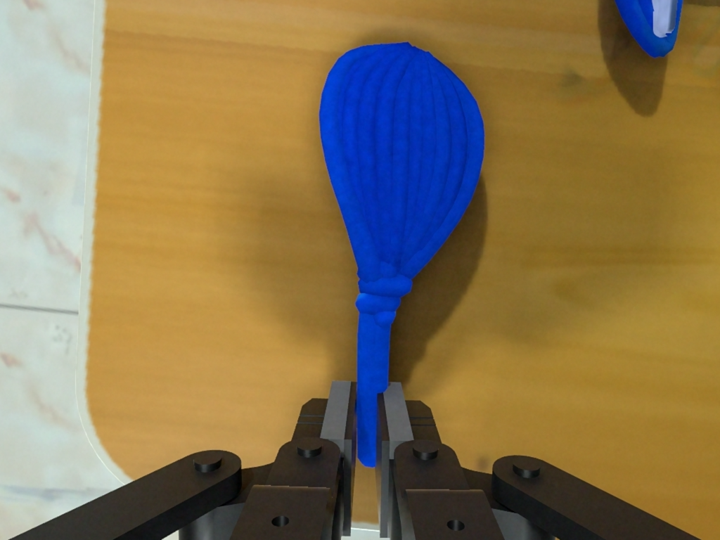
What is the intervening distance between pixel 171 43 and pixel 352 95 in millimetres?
60

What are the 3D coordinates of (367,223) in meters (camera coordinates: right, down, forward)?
(0.002, -0.011, 0.134)

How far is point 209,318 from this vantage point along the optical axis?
0.542ft

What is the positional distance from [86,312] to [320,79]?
0.313 ft

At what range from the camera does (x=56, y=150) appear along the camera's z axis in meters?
0.62

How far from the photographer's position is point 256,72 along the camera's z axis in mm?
161

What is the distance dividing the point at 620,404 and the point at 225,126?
14.0cm

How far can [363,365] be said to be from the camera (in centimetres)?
14.1

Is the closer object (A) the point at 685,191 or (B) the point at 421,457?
(B) the point at 421,457

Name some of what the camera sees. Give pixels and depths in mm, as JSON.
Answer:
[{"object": "blue petal", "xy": [391, 140], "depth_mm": 134}]

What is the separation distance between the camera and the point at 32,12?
616mm

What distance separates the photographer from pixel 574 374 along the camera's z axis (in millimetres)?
166

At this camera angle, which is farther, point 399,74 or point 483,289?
point 483,289

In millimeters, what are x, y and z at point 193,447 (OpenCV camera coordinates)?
(-49, 52, 167)

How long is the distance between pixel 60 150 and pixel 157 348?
555 mm

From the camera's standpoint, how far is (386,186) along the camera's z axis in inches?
5.20

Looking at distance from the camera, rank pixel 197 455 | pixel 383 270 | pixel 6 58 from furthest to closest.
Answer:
1. pixel 6 58
2. pixel 383 270
3. pixel 197 455

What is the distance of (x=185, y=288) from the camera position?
165mm
